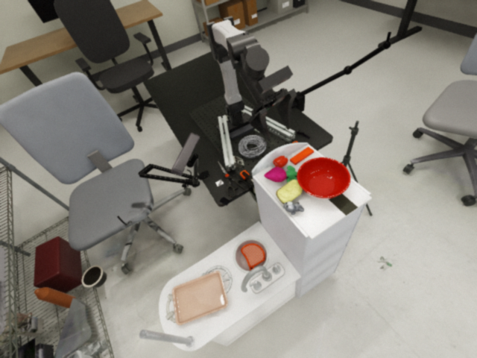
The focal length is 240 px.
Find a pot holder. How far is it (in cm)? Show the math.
Location: (258, 253)
Edge pixels: (248, 243), (258, 264)
Apparent span = √((258 − 248)² + (264 − 243)²) = 23 px
Physical span ≈ 10.0 cm
Distance = focal length × physical span ÷ apparent span = 240 × 10.0 ÷ 23 = 104.3 cm
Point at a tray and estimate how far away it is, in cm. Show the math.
Location: (202, 291)
Edge pixels: (174, 307), (224, 287)
Apparent span = √((224 − 174)² + (307 − 287)²) = 54 px
Physical span ≈ 21.6 cm
Distance = focal length × physical span ÷ apparent span = 240 × 21.6 ÷ 54 = 96.0 cm
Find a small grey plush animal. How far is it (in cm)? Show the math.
Location: (294, 209)
Edge pixels: (282, 207), (303, 209)
Apparent span = √((303 − 282)² + (209 − 207)²) = 21 px
Physical span ≈ 6.5 cm
Distance = focal length × physical span ÷ apparent span = 240 × 6.5 ÷ 21 = 74.3 cm
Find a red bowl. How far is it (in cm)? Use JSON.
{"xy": [325, 185], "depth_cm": 80.0}
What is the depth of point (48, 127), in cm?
130.8
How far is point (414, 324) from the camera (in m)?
1.198
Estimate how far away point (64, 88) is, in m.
1.264
